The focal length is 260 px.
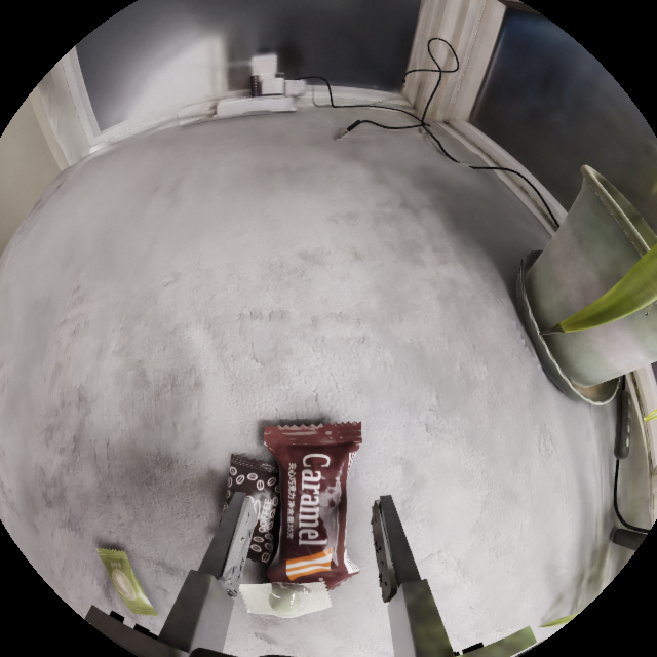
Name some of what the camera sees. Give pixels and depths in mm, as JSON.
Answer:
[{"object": "brown chocolate bar", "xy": [309, 477], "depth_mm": 97}, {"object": "white electrical adapter", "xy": [272, 95], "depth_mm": 302}, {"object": "potted spider plant", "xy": [584, 274], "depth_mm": 104}]

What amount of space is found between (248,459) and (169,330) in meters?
0.092

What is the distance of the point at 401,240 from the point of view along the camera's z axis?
0.192 meters

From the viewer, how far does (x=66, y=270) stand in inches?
6.22

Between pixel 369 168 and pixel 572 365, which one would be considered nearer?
pixel 572 365

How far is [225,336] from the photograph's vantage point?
144 mm

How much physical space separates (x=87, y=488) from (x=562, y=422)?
0.323m

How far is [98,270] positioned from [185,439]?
0.170m

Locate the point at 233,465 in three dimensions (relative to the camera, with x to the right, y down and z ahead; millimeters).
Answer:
(-46, 67, 110)

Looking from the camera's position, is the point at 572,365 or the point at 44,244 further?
the point at 44,244

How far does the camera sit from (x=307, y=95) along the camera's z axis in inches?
14.26

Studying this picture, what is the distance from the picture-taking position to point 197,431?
118mm

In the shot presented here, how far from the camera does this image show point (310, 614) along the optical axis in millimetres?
75

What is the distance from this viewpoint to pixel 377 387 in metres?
0.138

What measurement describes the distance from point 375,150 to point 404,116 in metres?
0.234

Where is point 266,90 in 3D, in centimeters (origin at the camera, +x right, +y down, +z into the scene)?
(-10.1, -38.5, 29.2)

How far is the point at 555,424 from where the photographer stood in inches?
5.09

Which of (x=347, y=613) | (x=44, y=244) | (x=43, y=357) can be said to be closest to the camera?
(x=347, y=613)
